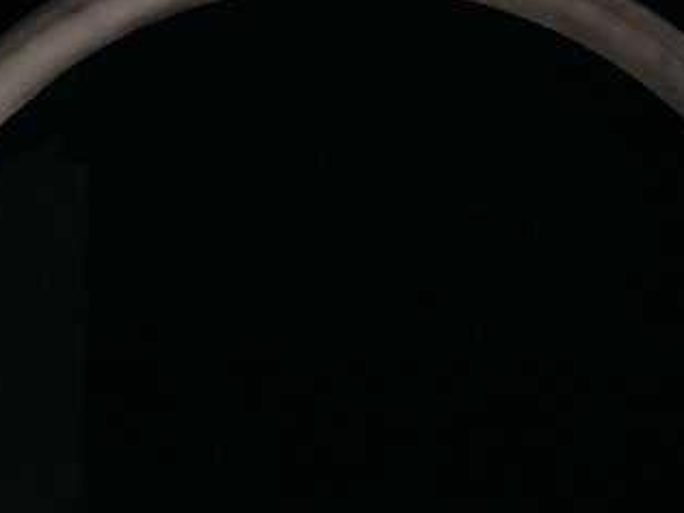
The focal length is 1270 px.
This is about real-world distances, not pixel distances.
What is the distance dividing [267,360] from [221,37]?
0.021 m

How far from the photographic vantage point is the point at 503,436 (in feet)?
0.270

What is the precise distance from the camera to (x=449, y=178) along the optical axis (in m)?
0.079

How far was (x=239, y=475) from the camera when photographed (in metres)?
0.084

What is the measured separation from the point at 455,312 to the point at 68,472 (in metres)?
0.027

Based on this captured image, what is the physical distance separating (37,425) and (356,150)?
2.7 cm

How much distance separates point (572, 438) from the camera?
0.269 feet

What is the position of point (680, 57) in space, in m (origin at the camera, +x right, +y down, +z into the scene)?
(0.020, -0.012, 0.074)

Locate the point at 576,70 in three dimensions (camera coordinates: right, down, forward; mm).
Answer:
(14, -11, 76)

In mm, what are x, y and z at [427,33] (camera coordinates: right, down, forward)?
(5, -13, 76)

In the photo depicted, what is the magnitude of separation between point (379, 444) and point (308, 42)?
0.026m

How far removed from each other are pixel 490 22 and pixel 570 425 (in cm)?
2.6

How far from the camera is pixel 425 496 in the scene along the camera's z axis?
8.4 centimetres

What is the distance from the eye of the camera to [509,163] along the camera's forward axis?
7.8 cm

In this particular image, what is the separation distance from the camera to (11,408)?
0.276ft

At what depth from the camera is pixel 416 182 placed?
79 millimetres

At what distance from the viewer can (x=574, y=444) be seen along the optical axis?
0.082 m
